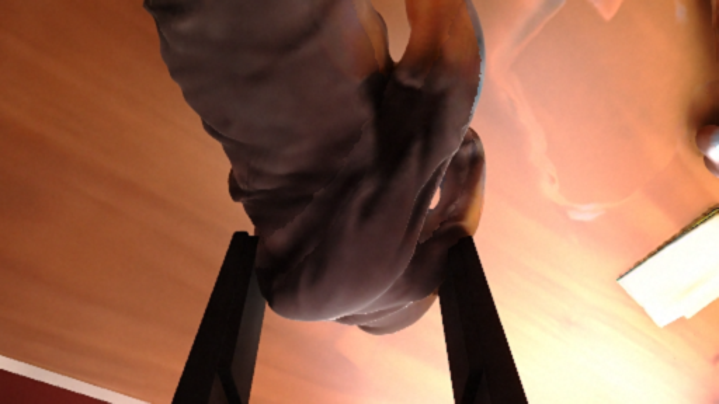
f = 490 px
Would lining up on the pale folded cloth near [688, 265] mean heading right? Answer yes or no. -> Yes.
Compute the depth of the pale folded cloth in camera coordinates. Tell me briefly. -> About 290 mm from the camera.
